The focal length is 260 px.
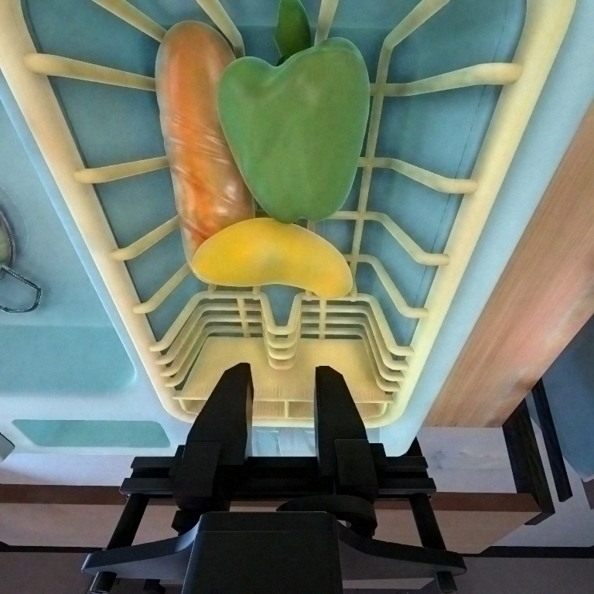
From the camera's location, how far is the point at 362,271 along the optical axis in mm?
161

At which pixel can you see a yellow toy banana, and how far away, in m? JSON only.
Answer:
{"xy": [267, 246], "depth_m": 0.099}

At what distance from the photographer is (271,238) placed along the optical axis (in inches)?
3.94

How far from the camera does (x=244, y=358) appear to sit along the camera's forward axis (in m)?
0.15

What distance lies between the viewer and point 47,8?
2.71 inches

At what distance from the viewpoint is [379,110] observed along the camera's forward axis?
0.11m

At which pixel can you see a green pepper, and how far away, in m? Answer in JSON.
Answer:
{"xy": [270, 121], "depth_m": 0.075}

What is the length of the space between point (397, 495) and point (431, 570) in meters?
0.02

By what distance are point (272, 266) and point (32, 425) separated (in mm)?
210

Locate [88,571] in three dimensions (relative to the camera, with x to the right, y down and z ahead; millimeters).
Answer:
(-56, 74, 70)

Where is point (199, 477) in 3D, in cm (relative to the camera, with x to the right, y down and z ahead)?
(-2.9, 5.4, 7.9)

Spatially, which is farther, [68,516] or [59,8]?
[68,516]

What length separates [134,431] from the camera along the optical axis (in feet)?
0.62

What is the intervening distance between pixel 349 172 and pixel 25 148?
0.10m

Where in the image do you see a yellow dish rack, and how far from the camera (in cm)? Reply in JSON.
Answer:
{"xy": [274, 390], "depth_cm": 14.2}

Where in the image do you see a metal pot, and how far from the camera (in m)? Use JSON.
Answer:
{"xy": [5, 228], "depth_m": 0.147}

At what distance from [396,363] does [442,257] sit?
56 mm

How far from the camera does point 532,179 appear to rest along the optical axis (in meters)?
0.08

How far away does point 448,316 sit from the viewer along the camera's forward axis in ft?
0.37

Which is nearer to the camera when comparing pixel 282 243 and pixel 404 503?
pixel 282 243
